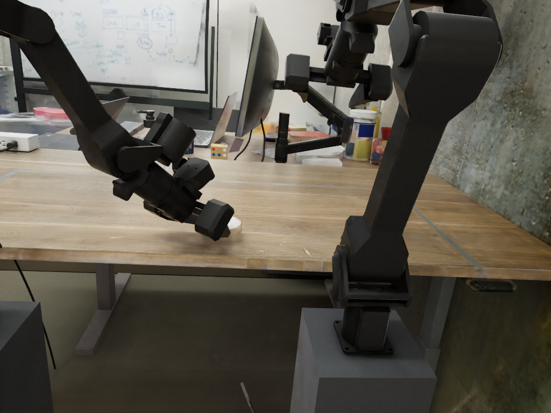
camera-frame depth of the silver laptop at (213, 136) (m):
1.74
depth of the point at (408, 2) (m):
0.36
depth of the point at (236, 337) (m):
1.90
